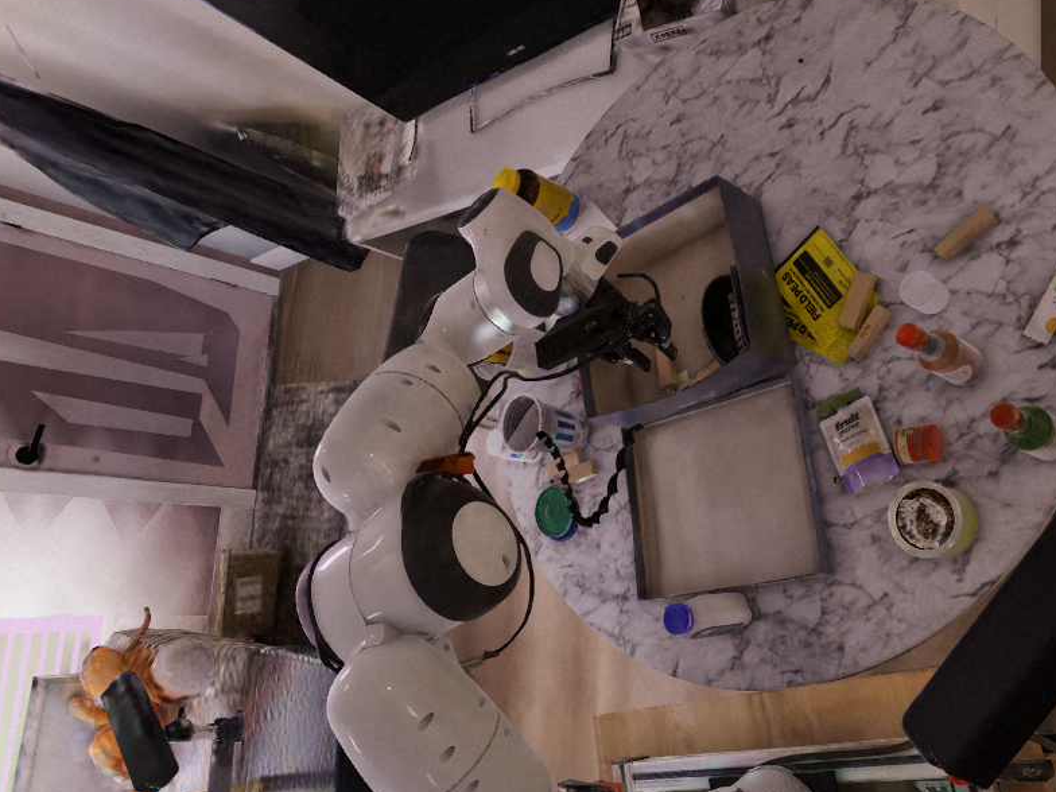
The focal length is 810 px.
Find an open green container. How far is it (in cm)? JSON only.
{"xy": [943, 508], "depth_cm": 94.1}
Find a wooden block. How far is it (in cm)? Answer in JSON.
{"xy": [974, 222], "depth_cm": 99.1}
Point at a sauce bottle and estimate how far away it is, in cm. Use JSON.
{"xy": [944, 357], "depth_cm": 90.8}
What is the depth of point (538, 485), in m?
1.45
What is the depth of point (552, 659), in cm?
237.9
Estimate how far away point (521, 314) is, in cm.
92.6
